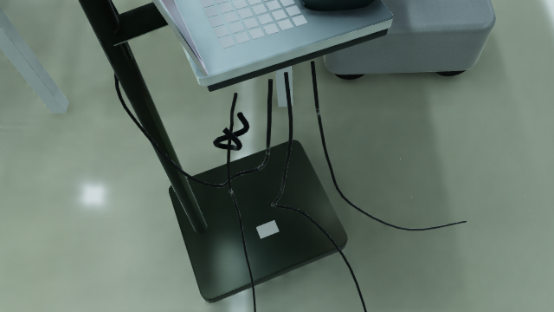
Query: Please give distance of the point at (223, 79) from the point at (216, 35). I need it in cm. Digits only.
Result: 5.9
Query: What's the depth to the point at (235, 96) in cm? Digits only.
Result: 53.5
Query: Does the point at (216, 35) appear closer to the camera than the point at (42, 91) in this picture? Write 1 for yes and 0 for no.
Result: 1
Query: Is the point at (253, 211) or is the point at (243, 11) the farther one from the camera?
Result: point at (253, 211)
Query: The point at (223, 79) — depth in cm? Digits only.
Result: 52.6
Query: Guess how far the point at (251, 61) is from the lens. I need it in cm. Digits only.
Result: 52.5
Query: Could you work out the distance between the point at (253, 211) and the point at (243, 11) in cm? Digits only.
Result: 77.5
